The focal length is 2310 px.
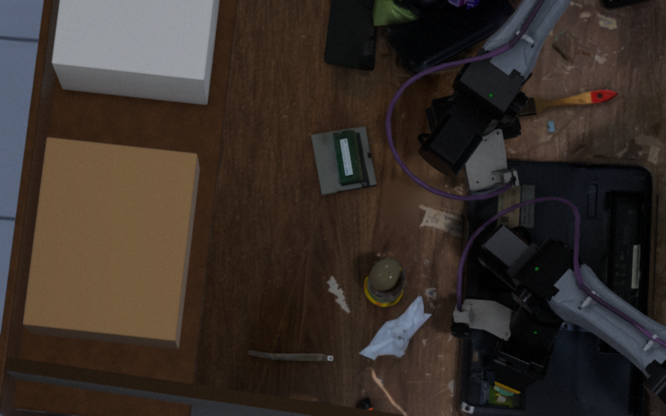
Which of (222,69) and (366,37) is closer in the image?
(222,69)

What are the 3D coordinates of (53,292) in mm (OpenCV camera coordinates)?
(-291, 88, 2402)

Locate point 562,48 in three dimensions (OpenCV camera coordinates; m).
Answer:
(0.307, -0.213, 3.081)

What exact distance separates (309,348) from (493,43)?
1.719 ft

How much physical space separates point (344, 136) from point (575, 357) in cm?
41.9

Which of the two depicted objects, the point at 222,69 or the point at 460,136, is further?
the point at 460,136

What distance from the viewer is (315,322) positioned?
3.013 metres

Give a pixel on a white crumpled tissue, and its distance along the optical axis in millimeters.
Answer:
(385, 337), 3006 millimeters

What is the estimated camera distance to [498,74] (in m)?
2.726

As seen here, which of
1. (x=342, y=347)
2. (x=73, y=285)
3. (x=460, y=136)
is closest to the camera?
(x=73, y=285)

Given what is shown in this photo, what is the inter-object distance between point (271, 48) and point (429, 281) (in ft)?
1.229

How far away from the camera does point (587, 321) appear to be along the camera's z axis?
8.867 ft

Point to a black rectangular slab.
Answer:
[346, 33]

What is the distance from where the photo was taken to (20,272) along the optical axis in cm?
241.4

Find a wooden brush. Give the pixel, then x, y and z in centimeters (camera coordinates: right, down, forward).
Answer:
(539,104), at (27.4, -13.8, 306.0)

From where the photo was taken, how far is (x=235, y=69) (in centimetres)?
306.4

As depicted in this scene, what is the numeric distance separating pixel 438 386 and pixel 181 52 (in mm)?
776

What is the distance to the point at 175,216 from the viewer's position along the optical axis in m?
2.418

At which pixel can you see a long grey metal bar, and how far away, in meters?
[317,358], 3.003 meters

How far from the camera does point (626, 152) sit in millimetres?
3061

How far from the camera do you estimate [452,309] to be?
3021 millimetres
